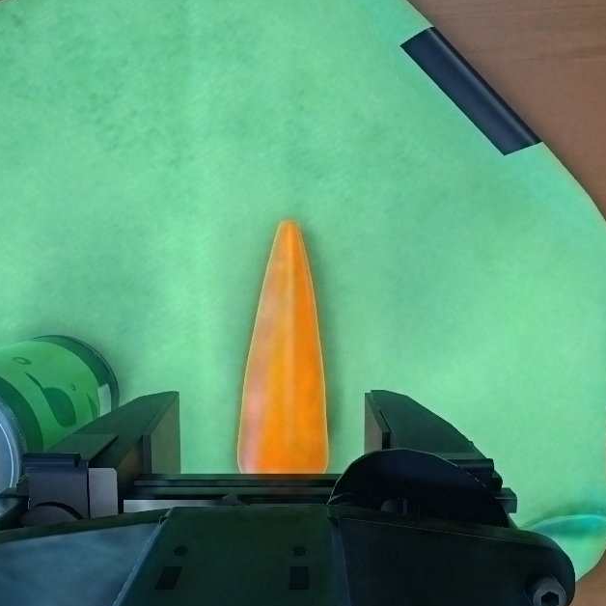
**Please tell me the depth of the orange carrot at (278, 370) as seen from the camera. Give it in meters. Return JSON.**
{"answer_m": 0.148}

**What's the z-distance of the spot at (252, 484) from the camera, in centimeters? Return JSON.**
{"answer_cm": 9.7}

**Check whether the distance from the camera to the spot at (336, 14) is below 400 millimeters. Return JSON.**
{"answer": true}

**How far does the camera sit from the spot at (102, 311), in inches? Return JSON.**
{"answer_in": 6.8}

